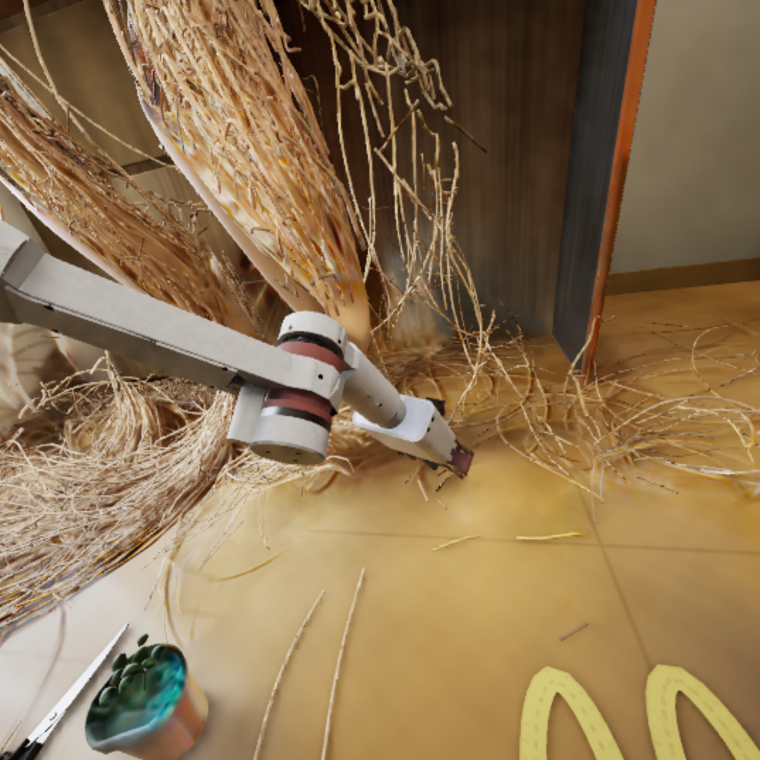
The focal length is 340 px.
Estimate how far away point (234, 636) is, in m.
0.358
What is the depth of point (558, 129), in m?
0.670
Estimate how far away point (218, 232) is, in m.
0.670
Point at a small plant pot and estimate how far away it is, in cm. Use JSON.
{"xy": [152, 705], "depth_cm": 26.2}
